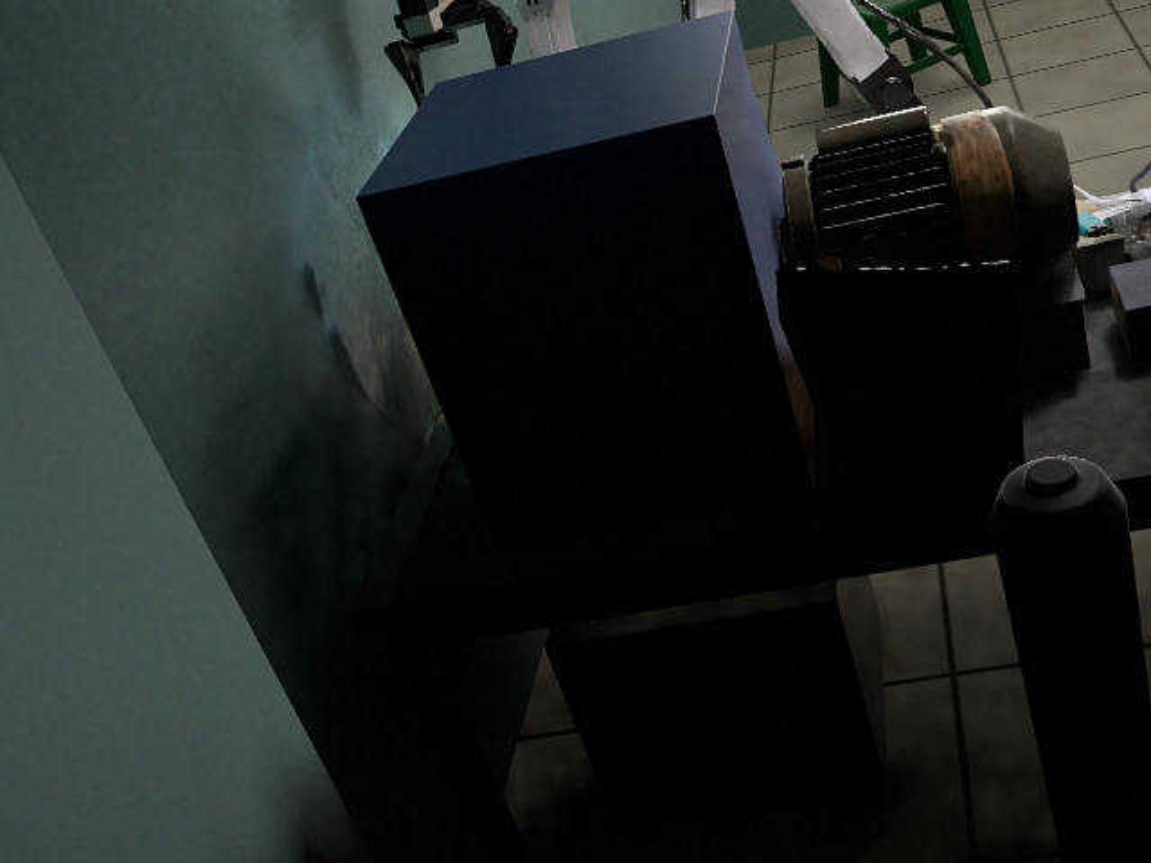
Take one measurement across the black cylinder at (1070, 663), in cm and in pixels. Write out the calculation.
Physical span ≈ 10.2 cm
Edges: (1021, 670), (1145, 655)
Span in pixels = √((1145 − 1021)² + (670 − 655)²) = 125 px
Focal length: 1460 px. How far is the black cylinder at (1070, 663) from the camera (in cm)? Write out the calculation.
Depth = focal length × physical span ÷ span in pixels = 1460 × 10.2 ÷ 125 = 119.1 cm
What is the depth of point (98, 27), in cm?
115.9
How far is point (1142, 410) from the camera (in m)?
1.316
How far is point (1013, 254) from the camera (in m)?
1.346
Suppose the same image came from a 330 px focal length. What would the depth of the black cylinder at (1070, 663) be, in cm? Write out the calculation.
Depth = focal length × physical span ÷ span in pixels = 330 × 10.2 ÷ 125 = 26.9 cm
